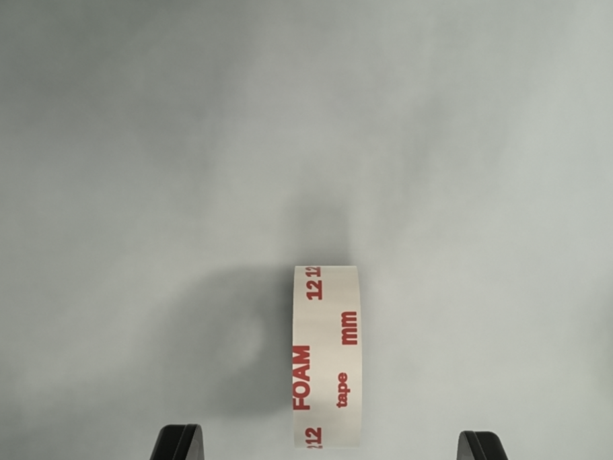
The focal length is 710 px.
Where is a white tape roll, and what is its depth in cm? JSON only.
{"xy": [323, 348], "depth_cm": 16.1}
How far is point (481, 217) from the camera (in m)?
0.198
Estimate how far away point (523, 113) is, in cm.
18.9
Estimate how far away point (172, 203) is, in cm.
19.6
